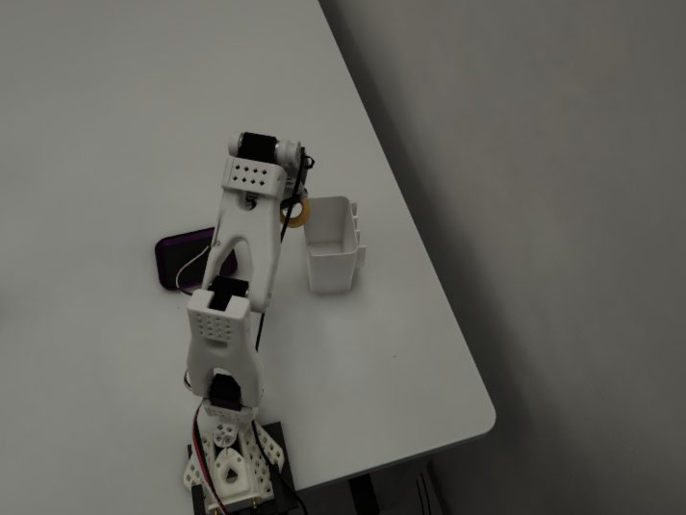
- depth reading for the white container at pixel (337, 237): 791mm
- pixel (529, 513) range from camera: 809mm
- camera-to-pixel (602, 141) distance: 493mm
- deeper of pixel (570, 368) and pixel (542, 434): pixel (542, 434)
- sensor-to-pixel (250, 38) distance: 1061mm
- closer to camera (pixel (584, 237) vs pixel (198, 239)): pixel (584, 237)
